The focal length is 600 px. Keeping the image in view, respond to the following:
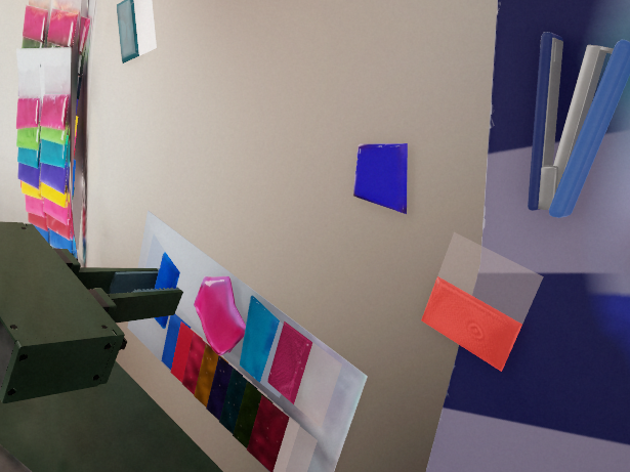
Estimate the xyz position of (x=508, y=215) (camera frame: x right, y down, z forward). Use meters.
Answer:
(0.116, -0.012, 0.357)

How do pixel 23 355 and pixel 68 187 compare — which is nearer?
pixel 23 355

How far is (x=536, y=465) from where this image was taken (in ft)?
1.178

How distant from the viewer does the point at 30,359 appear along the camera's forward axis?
0.352 m

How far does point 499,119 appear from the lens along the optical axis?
356mm

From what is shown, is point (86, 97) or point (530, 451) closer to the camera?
point (530, 451)

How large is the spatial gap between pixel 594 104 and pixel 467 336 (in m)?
0.157

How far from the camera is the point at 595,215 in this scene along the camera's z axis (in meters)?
0.324

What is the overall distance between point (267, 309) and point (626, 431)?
11.02 inches

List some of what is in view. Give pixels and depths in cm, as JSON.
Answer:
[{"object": "pink packet", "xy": [218, 300], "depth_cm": 53.7}, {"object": "red-orange packet", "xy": [476, 318], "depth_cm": 37.1}, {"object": "blue stapler", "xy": [580, 147], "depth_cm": 30.7}, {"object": "blue packet", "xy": [158, 259], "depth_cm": 51.9}, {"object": "teal packet", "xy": [131, 19], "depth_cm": 60.6}]

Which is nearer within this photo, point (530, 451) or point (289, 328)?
point (530, 451)

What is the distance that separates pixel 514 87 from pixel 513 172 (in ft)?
0.162

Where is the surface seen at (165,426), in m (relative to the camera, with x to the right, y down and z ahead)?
(-0.130, 0.165, 0.515)

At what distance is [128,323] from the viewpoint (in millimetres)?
671

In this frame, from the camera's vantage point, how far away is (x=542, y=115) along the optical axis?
31.9 cm

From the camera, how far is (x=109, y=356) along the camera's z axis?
397mm

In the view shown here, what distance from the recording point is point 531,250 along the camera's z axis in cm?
35.0
